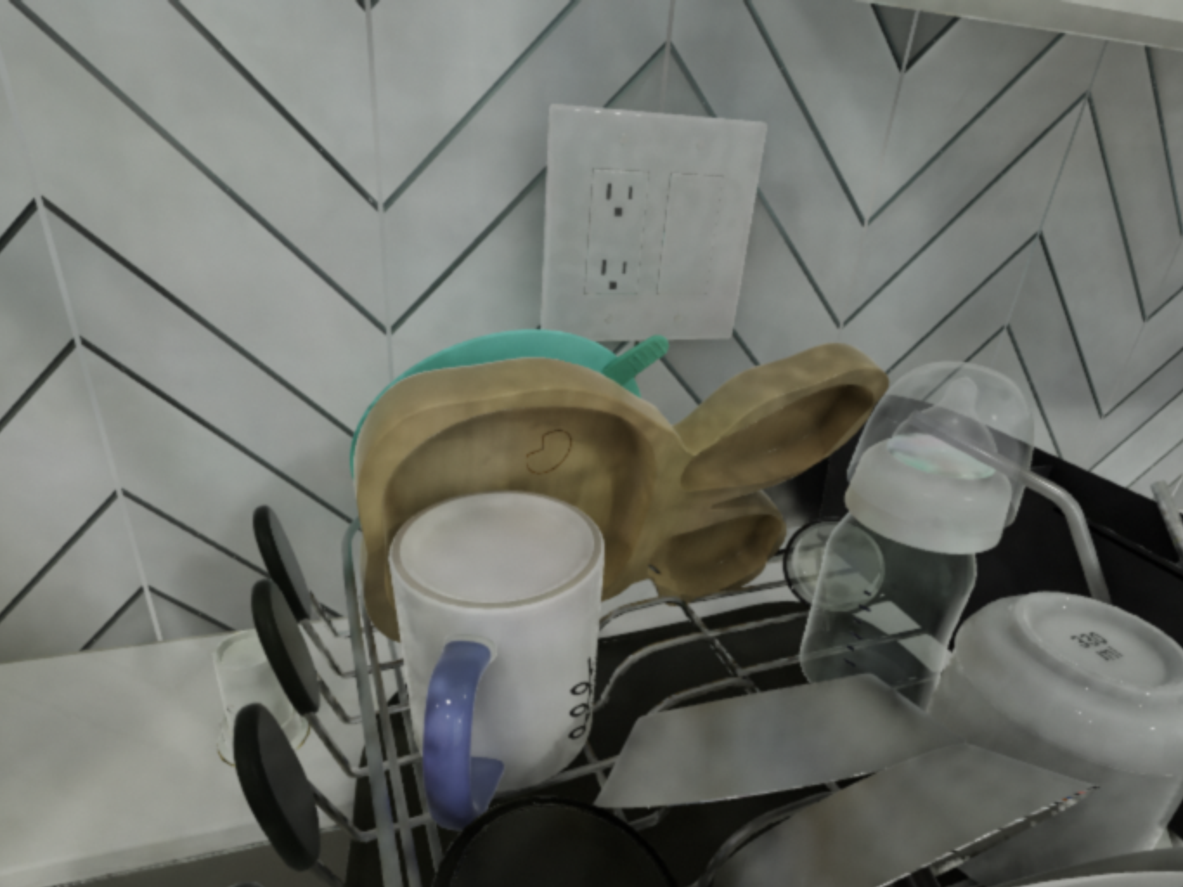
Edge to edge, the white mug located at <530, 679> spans 7.5 centimetres.
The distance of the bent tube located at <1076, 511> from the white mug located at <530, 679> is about 21.7 centimetres.
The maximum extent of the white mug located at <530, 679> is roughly 12.3 centimetres.
